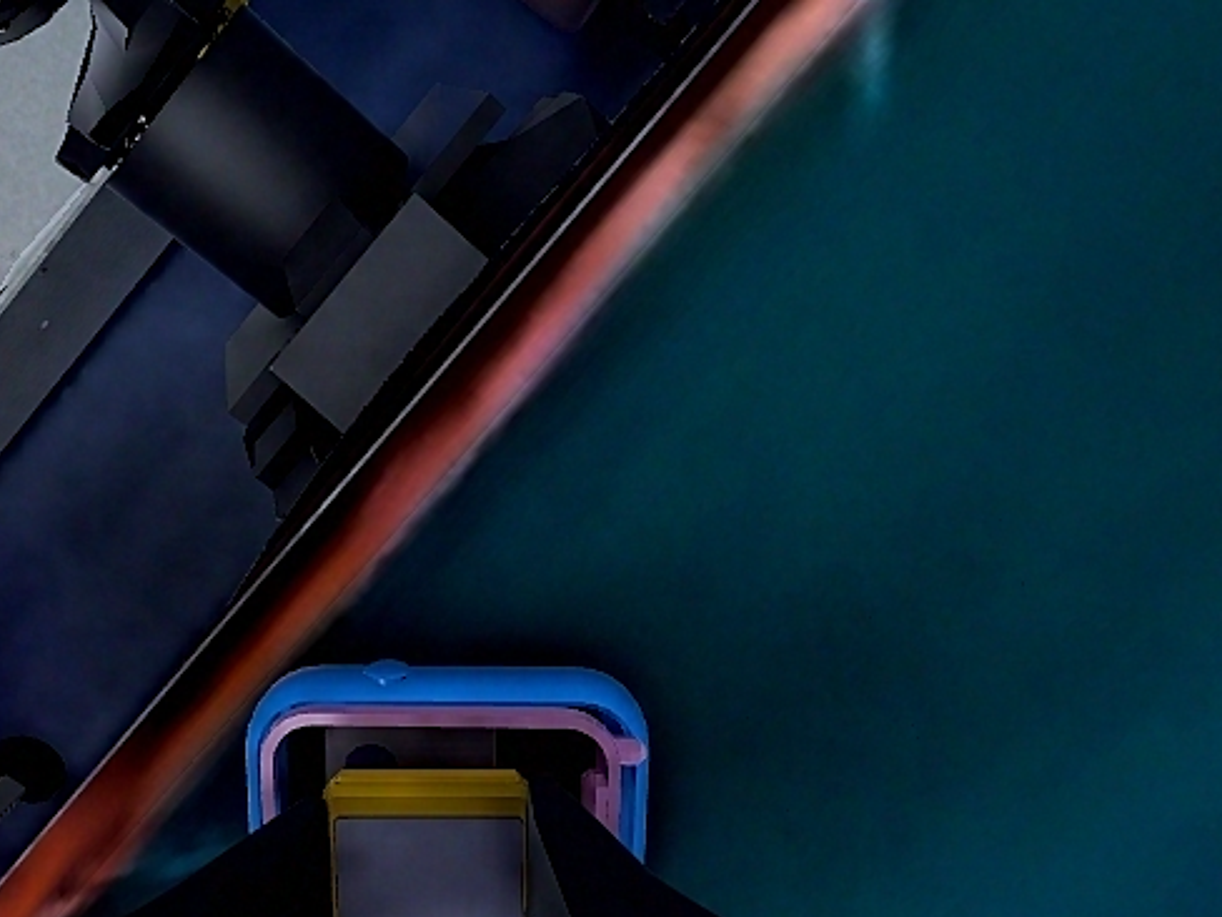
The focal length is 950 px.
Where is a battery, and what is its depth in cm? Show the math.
Location: (424, 915)
Opposite edges: (328, 878), (525, 878)
Size in the image = 525 − 328 = 197 px
Physical size ≈ 2.1 cm
Depth = focal length × physical size / size in the image = 950 × 2.1 / 197 = 10.1 cm
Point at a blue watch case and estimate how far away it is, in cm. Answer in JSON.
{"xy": [599, 687], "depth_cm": 10.8}
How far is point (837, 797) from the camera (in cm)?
12.0
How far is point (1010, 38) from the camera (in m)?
0.102
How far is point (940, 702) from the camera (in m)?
0.117
